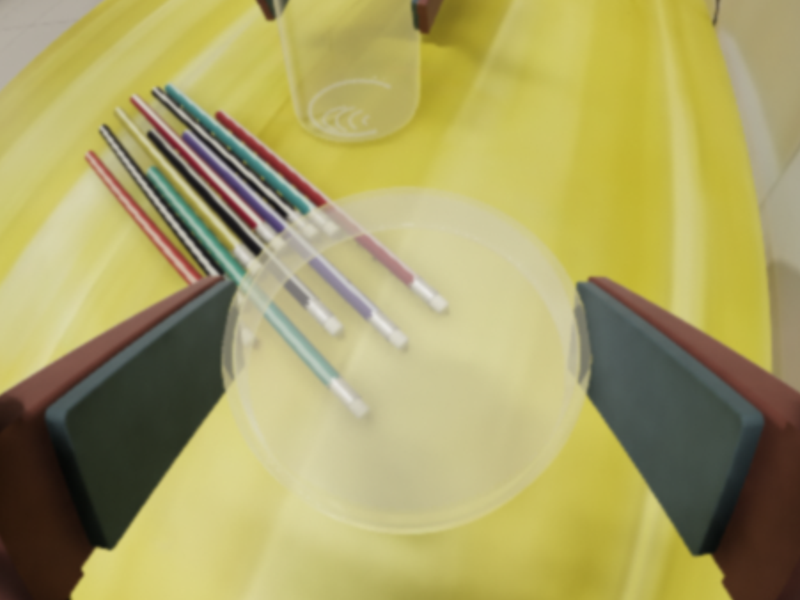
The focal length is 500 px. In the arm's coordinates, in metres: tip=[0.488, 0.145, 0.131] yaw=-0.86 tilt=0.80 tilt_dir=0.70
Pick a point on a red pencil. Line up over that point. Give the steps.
Red pencil: pixel (171, 254)
Spot straight below the gripper: (404, 421)
Offset right in the picture ≈ -0.108 m
Offset up in the picture ≈ 0.073 m
Picture right, in the arm's axes = (cos(yaw), sin(yaw)) = (cos(-0.86), sin(-0.86)) = (0.652, -0.758)
Picture up, in the arm's axes = (-sin(yaw), cos(yaw)) = (0.758, 0.652)
Move = offset right · picture right + offset up · picture up = -0.108 · (0.652, -0.758) + 0.073 · (0.758, 0.652) = (-0.015, 0.129) m
Target = tip + move = (0.488, 0.145) + (-0.015, 0.129) = (0.473, 0.274) m
Distance to move = √((-0.015)² + 0.129²) = 0.130 m
Lined up to begin with (within 0.02 m)? 0.130 ≥ 0.02, so no
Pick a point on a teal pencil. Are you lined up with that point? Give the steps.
Teal pencil: pixel (215, 126)
Spot straight below the gripper: (404, 421)
Offset right in the picture ≈ -0.108 m
Offset up in the picture ≈ 0.163 m
Picture right, in the arm's axes = (cos(yaw), sin(yaw)) = (cos(-0.86), sin(-0.86)) = (0.652, -0.758)
Picture up, in the arm's axes = (-sin(yaw), cos(yaw)) = (0.758, 0.652)
Move = offset right · picture right + offset up · picture up = -0.108 · (0.652, -0.758) + 0.163 · (0.758, 0.652) = (0.053, 0.188) m
Target = tip + move = (0.488, 0.145) + (0.053, 0.188) = (0.541, 0.333) m
Distance to move = √(0.053² + 0.188²) = 0.195 m
Lined up (within 0.02 m)? 0.195 ≥ 0.02, so no
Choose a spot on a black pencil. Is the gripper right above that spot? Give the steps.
Black pencil: pixel (210, 196)
Spot straight below the gripper: (404, 421)
Offset right in the picture ≈ -0.097 m
Offset up in the picture ≈ 0.108 m
Picture right, in the arm's axes = (cos(yaw), sin(yaw)) = (cos(-0.86), sin(-0.86)) = (0.652, -0.758)
Picture up, in the arm's axes = (-sin(yaw), cos(yaw)) = (0.758, 0.652)
Move = offset right · picture right + offset up · picture up = -0.097 · (0.652, -0.758) + 0.108 · (0.758, 0.652) = (0.019, 0.144) m
Target = tip + move = (0.488, 0.145) + (0.019, 0.144) = (0.507, 0.289) m
Distance to move = √(0.019² + 0.144²) = 0.145 m
Lined up (within 0.02 m)? 0.145 ≥ 0.02, so no
